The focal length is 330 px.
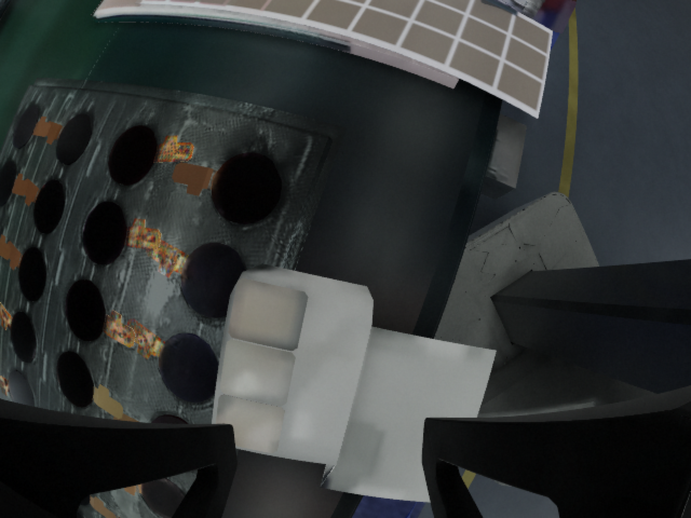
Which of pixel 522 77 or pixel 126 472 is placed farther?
pixel 522 77

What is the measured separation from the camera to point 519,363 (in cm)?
60.4

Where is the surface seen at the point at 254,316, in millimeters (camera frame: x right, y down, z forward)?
(-40, 25, 141)

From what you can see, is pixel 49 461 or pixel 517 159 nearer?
pixel 49 461

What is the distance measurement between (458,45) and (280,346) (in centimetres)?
20.5

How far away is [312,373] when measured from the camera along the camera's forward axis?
145 mm

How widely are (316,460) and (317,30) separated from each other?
250 mm

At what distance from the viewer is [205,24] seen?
0.190 metres

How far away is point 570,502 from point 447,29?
23.7 centimetres

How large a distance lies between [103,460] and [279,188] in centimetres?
15.9

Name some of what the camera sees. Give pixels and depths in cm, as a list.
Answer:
- off-white flat rectangle [338, 397]: 14.6 cm
- rounded square [260, 303]: 14.1 cm
- dark grey tray [144, 397]: 16.8 cm

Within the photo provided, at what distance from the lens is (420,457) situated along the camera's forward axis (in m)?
0.148

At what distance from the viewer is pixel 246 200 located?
0.575 feet

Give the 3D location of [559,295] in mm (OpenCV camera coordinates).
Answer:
(323, 55, 429)

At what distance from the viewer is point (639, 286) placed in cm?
28.3

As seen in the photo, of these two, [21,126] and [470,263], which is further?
[470,263]

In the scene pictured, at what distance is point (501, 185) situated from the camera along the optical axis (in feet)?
0.638

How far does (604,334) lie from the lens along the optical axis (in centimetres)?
31.8
